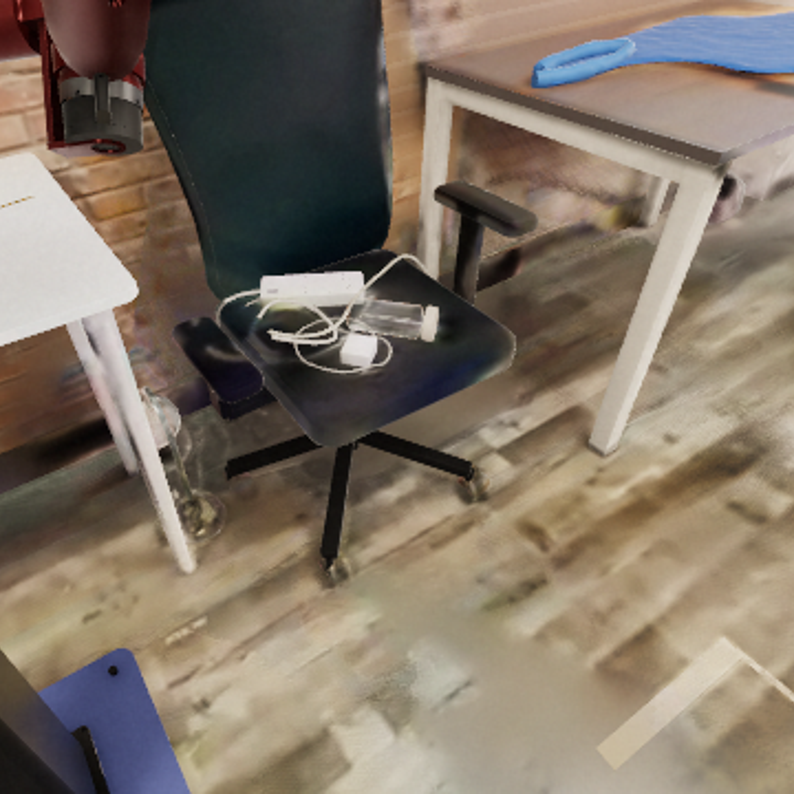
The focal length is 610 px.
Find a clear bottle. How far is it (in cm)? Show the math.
Pixel: (362, 312)
Endpoints: (346, 312), (423, 322)
Span in the image = √((423 − 346)² + (322 − 312)²) = 78 px
True span ≈ 14.7 cm
Distance from the camera = focal length × true span ÷ span in the image = 610 × 14.7 ÷ 78 = 115.0 cm
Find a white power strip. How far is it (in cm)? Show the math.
Pixel: (345, 287)
Endpoints: (260, 291), (361, 288)
Span in the image = √((361 − 260)² + (291 − 288)²) = 101 px
True span ≈ 21.1 cm
Distance from the camera = focal length × true span ÷ span in the image = 610 × 21.1 ÷ 101 = 127.4 cm
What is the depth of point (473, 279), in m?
1.33
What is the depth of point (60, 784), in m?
0.81
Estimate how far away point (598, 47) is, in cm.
143.5
